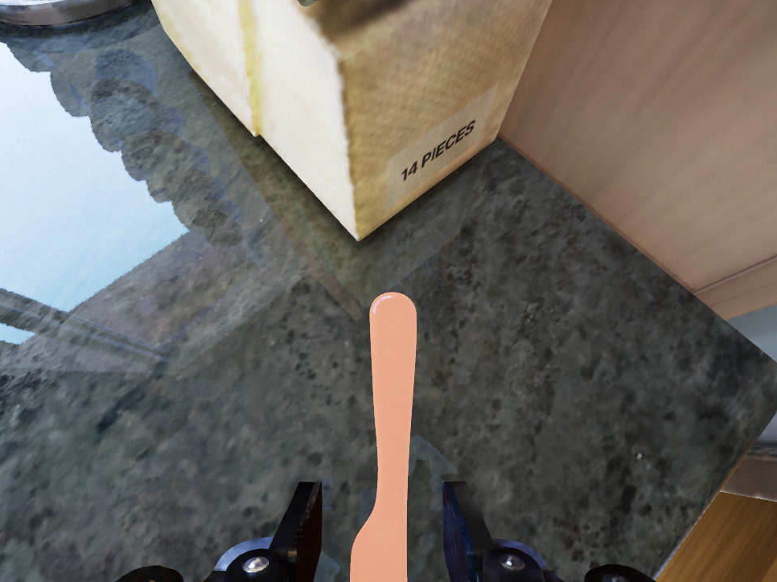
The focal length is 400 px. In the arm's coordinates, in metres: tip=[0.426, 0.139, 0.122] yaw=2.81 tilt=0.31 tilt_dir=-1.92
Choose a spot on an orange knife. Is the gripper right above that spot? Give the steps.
Orange knife: pixel (387, 544)
Where the gripper would land: (382, 493)
Gap right in the image ≈ 0.002 m
Gap up in the image ≈ -0.018 m
Image right, in the arm's axes = (cos(yaw), sin(yaw)) = (cos(2.81), sin(2.81)) = (-0.946, 0.326)
Image up, in the arm's axes = (-sin(yaw), cos(yaw)) = (-0.326, -0.946)
Move = gap right × image right + gap up × image up = 0.002 × (-0.946, 0.326) + (-0.018) × (-0.326, -0.946) = (0.004, 0.018) m
New position = tip + move = (0.426, 0.139) + (0.004, 0.018) = (0.430, 0.157) m
Length of the move = √(0.004² + 0.018²) = 0.018 m
Lined up (within 0.02 m)? 0.018 < 0.02, so yes
